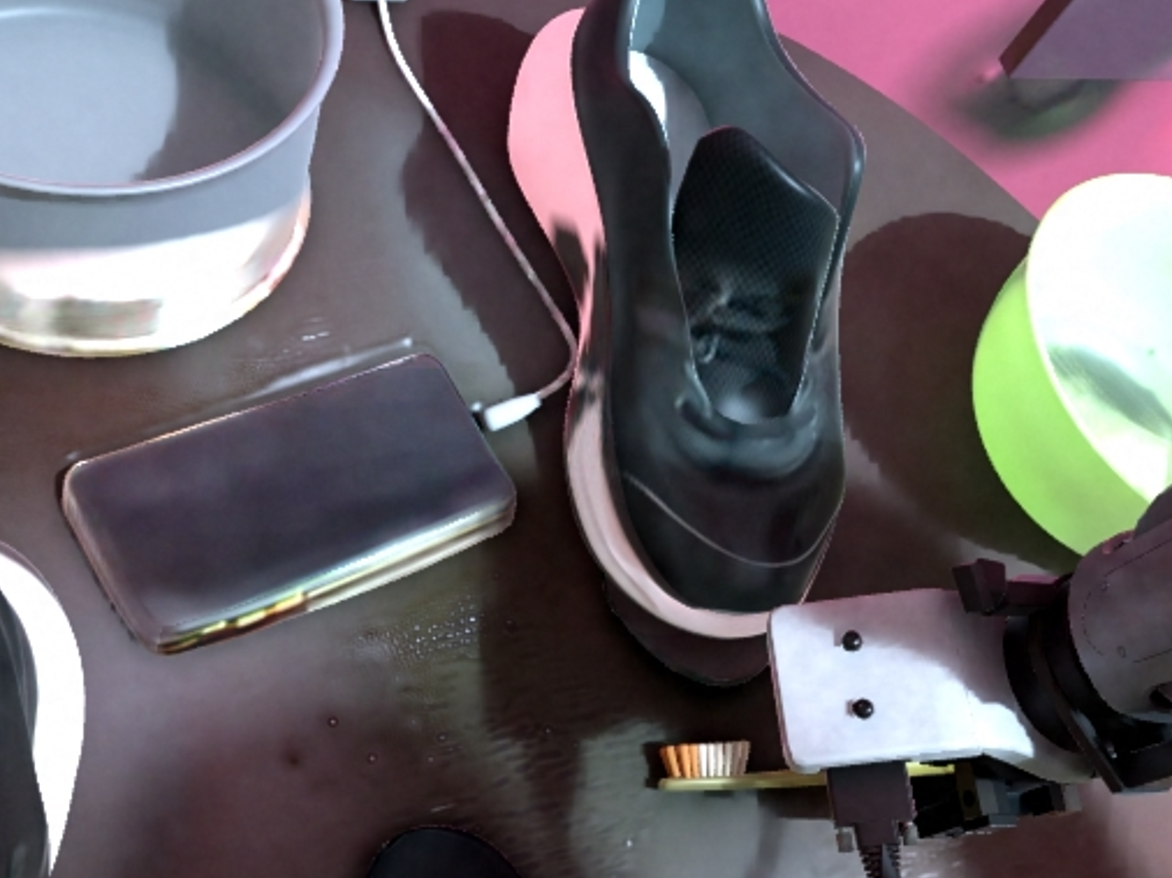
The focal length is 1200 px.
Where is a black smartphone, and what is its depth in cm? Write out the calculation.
Position in the image: (237, 485)
Edge pixels: (95, 570), (488, 443)
Size in pixels = √((488 − 95)² + (570 − 443)²) = 413 px
Actual size ≈ 14.8 cm
Distance from the camera = focal length × actual size ÷ size in pixels = 1200 × 14.8 ÷ 413 = 43.0 cm
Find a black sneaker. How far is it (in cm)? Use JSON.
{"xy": [649, 133], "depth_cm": 40.8}
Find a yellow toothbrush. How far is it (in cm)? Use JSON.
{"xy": [728, 761], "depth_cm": 43.8}
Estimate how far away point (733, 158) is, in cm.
38.5
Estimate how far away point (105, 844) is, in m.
0.38
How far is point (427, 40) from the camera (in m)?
0.56
